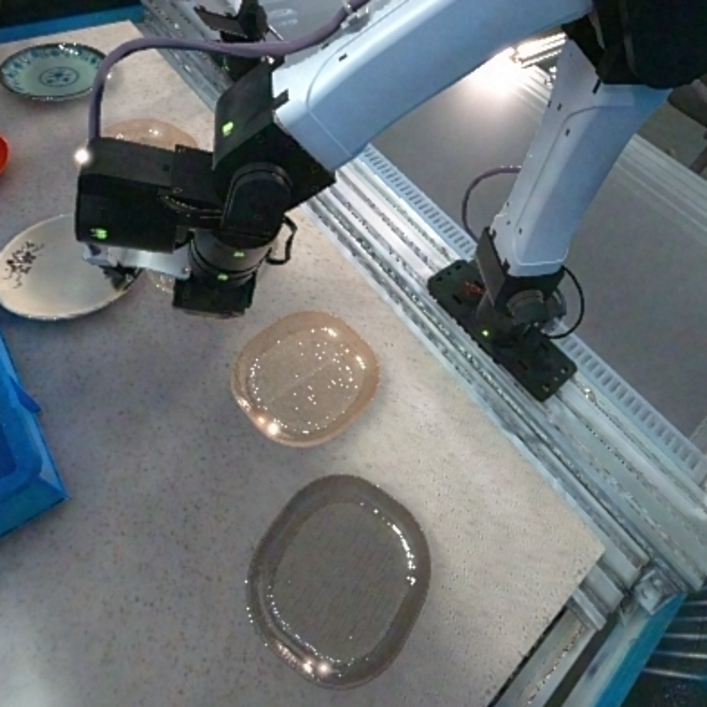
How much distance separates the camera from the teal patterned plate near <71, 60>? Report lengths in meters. 0.741 metres
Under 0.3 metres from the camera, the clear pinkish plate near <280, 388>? No
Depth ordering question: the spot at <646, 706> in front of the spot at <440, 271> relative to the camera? Yes
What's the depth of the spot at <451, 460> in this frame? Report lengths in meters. 0.495 metres
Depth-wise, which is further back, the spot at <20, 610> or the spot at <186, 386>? The spot at <186, 386>
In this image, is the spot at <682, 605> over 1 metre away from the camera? No
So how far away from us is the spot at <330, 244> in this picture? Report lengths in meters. 0.611 metres
